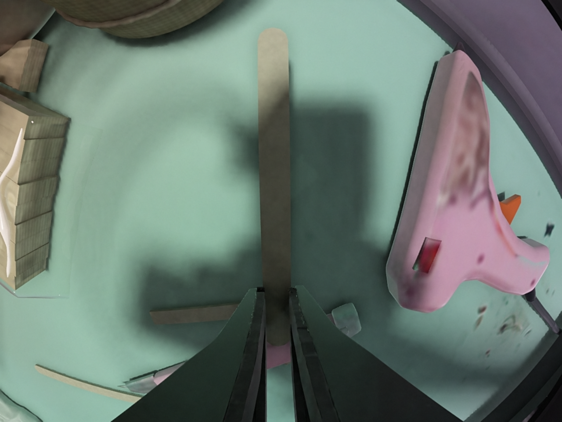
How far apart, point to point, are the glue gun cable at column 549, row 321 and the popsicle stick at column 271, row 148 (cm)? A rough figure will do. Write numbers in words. twenty-five centimetres
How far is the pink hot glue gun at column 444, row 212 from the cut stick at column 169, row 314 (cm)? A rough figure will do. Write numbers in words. fourteen centimetres
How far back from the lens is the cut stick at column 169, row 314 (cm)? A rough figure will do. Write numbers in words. thirteen centimetres
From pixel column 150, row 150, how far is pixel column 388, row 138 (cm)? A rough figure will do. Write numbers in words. eleven centimetres
